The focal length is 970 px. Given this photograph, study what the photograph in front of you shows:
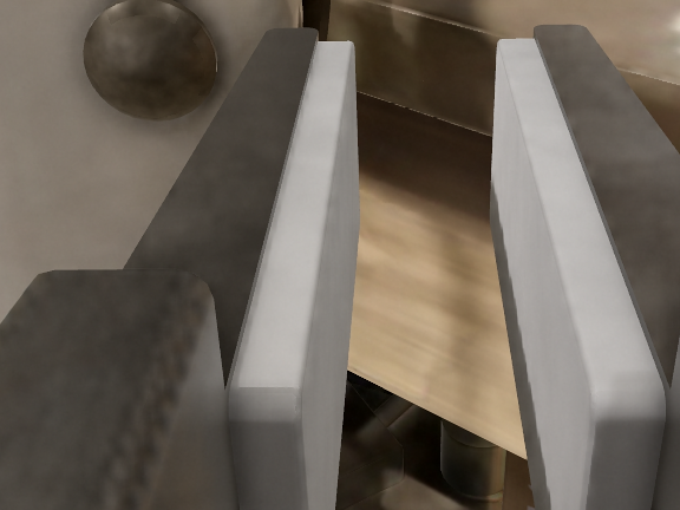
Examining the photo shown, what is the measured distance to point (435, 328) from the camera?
0.787 ft

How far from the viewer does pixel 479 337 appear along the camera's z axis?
0.758 ft

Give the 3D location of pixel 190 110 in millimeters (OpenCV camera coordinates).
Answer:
(-17, -16, 111)

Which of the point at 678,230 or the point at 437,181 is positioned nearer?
the point at 678,230

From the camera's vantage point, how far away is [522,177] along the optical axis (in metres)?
0.063

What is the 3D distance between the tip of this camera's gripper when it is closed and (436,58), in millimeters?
75

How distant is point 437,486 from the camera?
112.5 centimetres

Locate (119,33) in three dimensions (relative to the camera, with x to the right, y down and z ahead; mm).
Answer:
(-23, -23, 104)

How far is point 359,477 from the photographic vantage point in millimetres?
1083

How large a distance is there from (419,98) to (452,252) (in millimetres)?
66

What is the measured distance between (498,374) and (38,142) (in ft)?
0.480

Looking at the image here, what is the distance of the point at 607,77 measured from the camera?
6.9 cm

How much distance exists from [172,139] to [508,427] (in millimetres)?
151

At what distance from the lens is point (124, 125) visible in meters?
0.114

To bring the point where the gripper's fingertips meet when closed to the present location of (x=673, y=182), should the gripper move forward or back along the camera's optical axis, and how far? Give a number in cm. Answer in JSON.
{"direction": "back", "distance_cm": 3.1}

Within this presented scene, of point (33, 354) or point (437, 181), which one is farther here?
point (437, 181)

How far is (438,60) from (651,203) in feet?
0.356

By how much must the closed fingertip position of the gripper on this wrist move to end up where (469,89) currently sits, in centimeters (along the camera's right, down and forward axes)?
(1.3, -1.6, 7.0)

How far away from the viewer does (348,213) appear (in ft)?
0.237

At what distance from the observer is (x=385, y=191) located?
227 millimetres

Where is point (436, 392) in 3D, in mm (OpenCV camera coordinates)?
(25, 36, 252)

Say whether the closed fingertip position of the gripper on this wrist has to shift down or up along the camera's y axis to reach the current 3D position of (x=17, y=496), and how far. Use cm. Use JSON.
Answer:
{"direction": "down", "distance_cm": 1.7}

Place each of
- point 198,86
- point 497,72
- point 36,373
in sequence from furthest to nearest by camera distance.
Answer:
point 198,86 → point 497,72 → point 36,373

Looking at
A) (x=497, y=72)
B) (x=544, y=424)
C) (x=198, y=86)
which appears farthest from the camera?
(x=198, y=86)

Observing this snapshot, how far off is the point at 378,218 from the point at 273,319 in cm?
18.9

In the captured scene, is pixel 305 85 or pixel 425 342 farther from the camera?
pixel 425 342

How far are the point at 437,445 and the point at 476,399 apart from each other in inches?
37.66
